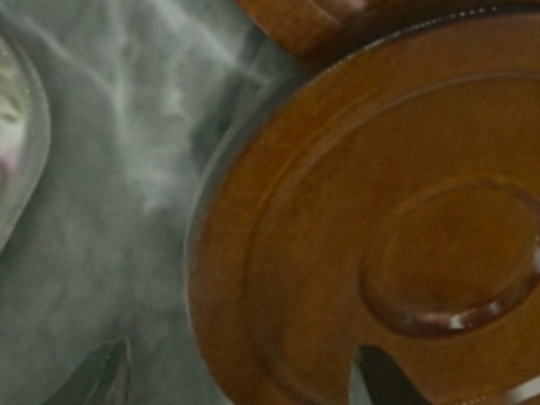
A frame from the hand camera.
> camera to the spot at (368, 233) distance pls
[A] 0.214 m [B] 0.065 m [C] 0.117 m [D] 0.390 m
A
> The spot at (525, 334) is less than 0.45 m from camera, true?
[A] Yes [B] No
A
